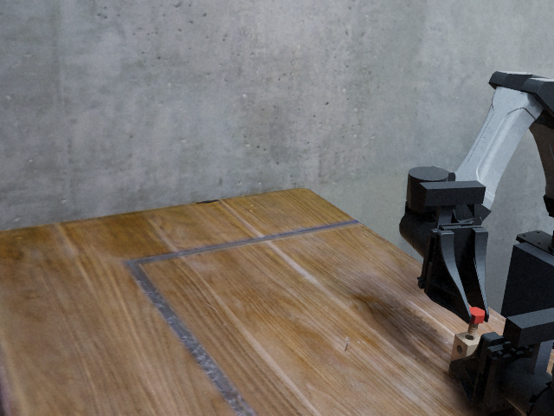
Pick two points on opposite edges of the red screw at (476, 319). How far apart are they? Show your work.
Physical size ≈ 3.6 cm
Opposite edges: (475, 334), (477, 307)
Size in pixels = √((477 − 475)² + (334 − 307)²) = 27 px
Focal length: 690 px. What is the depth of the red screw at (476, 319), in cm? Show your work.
Distance = focal length × physical size / size in pixels = 690 × 3.6 / 27 = 92.0 cm
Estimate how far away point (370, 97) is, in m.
1.613
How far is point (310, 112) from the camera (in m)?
1.557
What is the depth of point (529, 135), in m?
1.877
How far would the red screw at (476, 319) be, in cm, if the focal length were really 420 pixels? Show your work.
Distance = focal length × physical size / size in pixels = 420 × 3.6 / 27 = 56.0 cm
